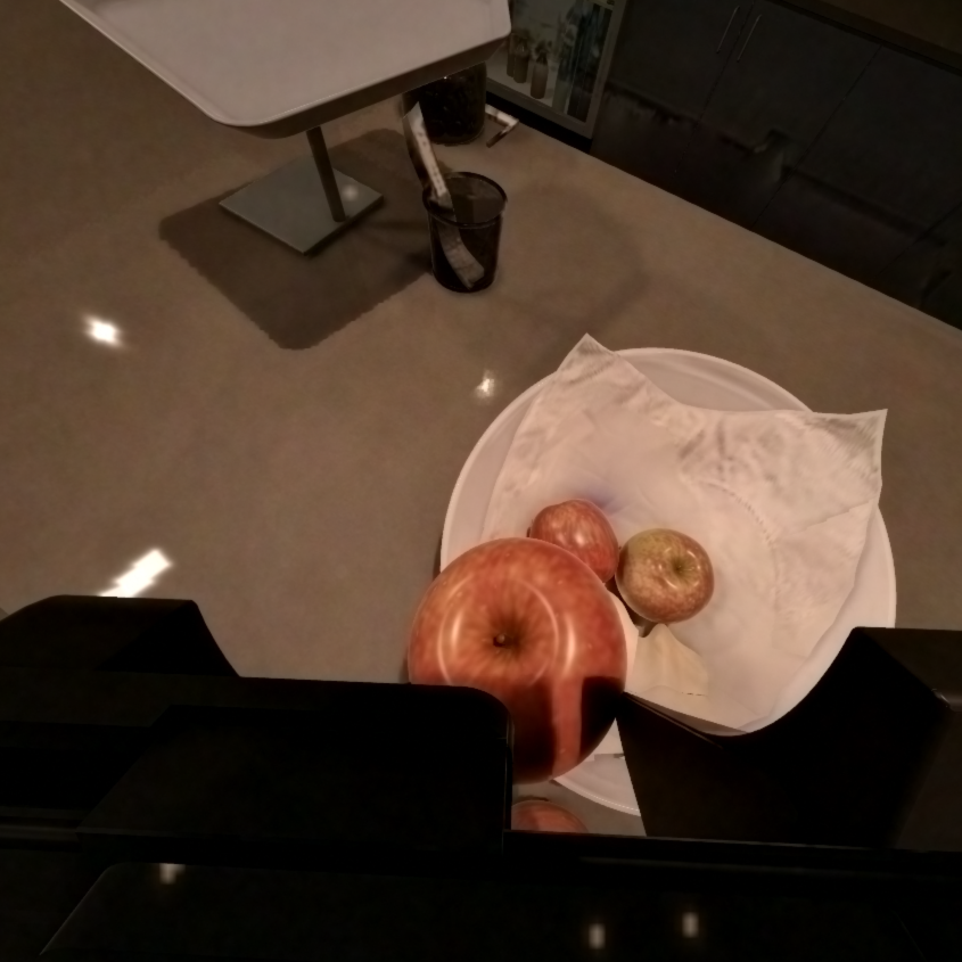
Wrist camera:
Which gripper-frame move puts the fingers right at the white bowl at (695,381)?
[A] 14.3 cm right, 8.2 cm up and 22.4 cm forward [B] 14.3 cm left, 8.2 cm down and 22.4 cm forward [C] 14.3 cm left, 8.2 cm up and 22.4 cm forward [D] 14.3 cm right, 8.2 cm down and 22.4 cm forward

[A]

